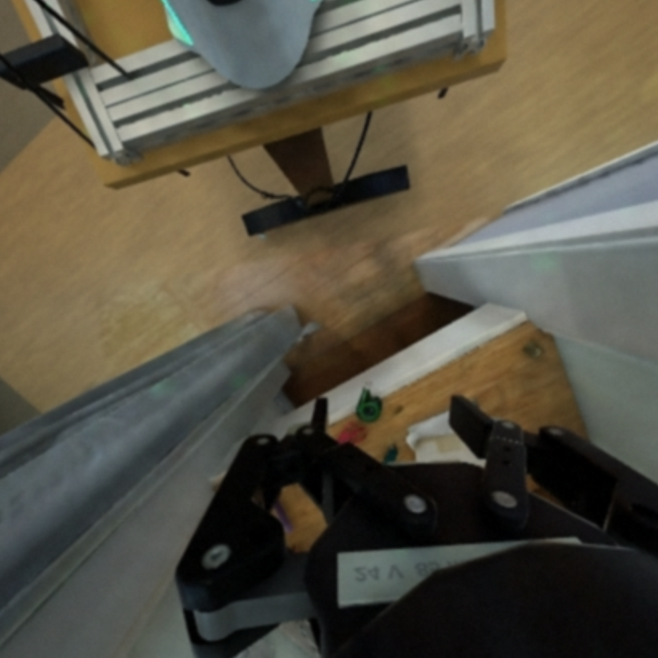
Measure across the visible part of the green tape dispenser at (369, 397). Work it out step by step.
Real size ≈ 8.1 cm
Opposite edges: (369, 380), (369, 422)
Size in pixels = 422 − 380 = 42 px
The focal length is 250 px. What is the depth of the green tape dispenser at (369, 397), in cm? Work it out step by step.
Depth = focal length × real size / size in pixels = 250 × 8.1 / 42 = 48.2 cm
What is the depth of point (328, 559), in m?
0.060
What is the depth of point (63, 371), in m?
1.280
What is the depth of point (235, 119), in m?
0.353
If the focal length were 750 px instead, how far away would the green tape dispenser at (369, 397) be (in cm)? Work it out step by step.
Depth = focal length × real size / size in pixels = 750 × 8.1 / 42 = 144.6 cm
